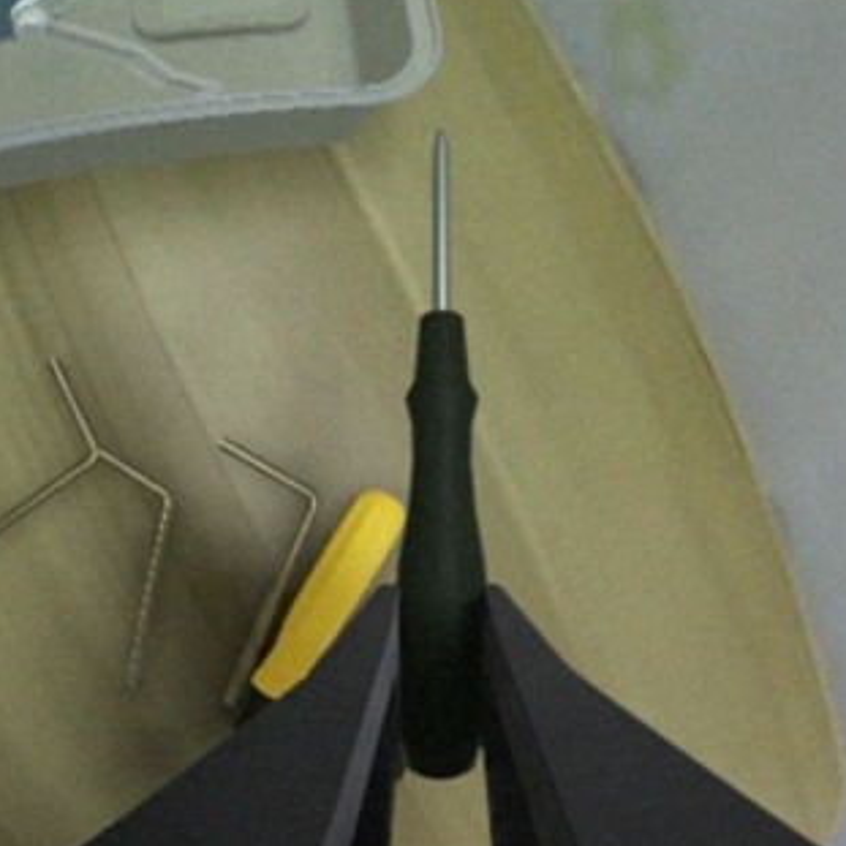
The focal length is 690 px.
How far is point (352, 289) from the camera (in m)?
0.235
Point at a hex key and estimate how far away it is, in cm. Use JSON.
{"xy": [55, 482], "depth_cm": 20.2}
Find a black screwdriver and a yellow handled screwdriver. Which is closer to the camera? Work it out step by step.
Black screwdriver: at (431, 752), depth ~ 10.3 cm
Yellow handled screwdriver: at (322, 610), depth ~ 21.5 cm
Comparison: 10.3 < 21.5
Closer to the camera: black screwdriver
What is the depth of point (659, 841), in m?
0.044
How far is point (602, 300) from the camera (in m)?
0.264
